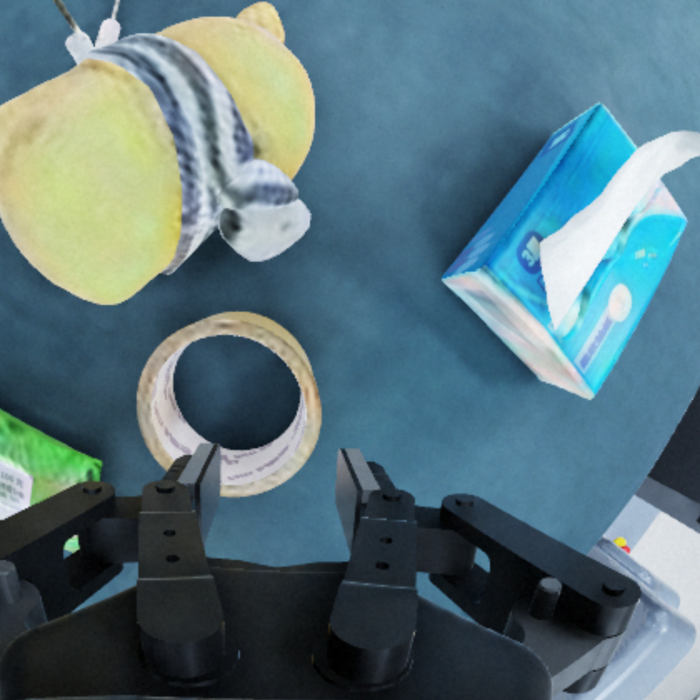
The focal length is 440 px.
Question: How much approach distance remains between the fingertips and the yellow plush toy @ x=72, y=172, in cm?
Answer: In the pointing direction, the distance still to close between the jaws and the yellow plush toy @ x=72, y=172 is 0.8 cm.

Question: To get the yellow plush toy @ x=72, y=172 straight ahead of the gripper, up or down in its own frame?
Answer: For pointing at the yellow plush toy @ x=72, y=172, the required vertical shift in the gripper's frame is up.

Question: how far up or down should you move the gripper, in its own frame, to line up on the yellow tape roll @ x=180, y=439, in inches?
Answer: In the tool frame, the vertical correction needed to align with the yellow tape roll @ x=180, y=439 is 0.7 in down.

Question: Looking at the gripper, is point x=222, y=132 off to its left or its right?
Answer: Compared with the jaws, point x=222, y=132 is off to the left.

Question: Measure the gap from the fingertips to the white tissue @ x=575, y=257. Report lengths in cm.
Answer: Right now, the white tissue @ x=575, y=257 is 14.6 cm from the gripper tips.

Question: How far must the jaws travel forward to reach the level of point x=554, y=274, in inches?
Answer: The forward distance from the fingertips along the approach axis to point x=554, y=274 is 0.6 in.

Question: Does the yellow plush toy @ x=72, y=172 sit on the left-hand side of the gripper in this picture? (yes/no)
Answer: yes

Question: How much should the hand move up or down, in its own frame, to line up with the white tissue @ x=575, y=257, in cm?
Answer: The gripper's vertical error to the white tissue @ x=575, y=257, expressed in its own frame, is 7.8 cm up.

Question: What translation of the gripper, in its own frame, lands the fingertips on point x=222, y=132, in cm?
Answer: Using the gripper's own axes, the move from the fingertips to point x=222, y=132 is 2.2 cm to the left, 12.5 cm up and 2.1 cm forward.

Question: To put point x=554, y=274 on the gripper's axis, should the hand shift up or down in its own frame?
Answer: In the end effector's frame, pointing straight at point x=554, y=274 requires the gripper to move up.

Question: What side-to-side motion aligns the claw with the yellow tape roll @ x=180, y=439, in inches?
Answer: The arm's lateral step to align the jaws with the yellow tape roll @ x=180, y=439 is 2.2 in to the left.

